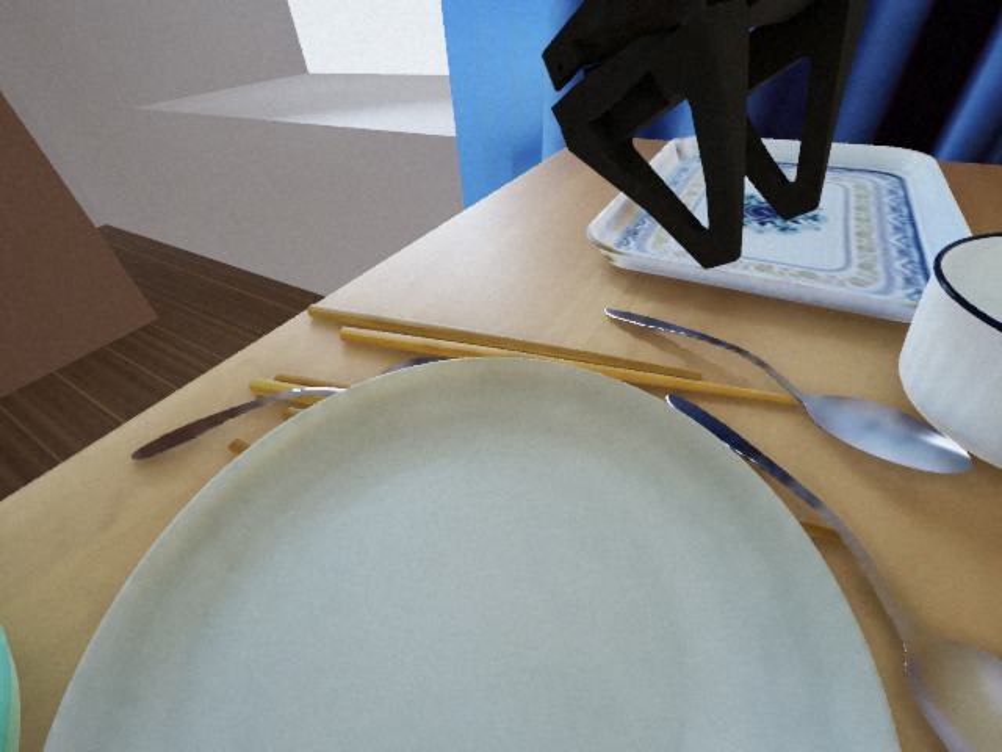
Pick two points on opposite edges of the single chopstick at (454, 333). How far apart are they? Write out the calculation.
Actual size ≈ 23.6 cm
Opposite edges: (307, 309), (702, 374)
Size in the image = √((702 - 307)² + (374 - 309)²) = 400 px
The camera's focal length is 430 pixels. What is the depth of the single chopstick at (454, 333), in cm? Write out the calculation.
Depth = focal length × actual size / size in the image = 430 × 23.6 / 400 = 25.4 cm
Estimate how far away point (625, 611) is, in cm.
12.9
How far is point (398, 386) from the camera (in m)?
0.180
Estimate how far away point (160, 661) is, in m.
0.122
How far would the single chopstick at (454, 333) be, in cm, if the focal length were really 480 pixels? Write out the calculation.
Depth = focal length × actual size / size in the image = 480 × 23.6 / 400 = 28.3 cm
